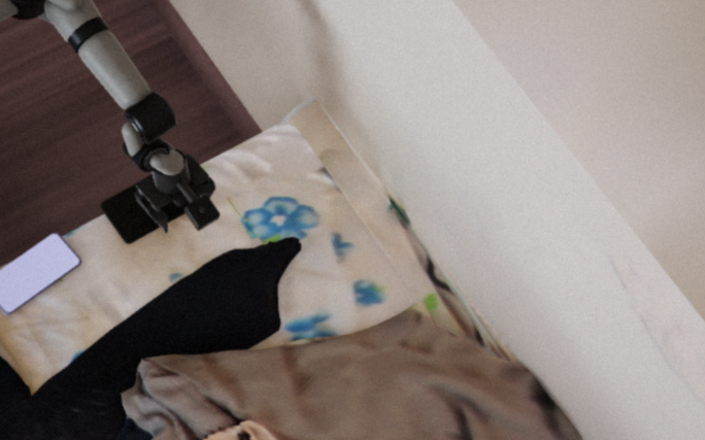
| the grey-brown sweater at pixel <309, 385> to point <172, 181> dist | 0.39 m. |
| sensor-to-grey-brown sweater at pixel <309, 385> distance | 2.60 m. |
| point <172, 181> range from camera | 2.65 m. |
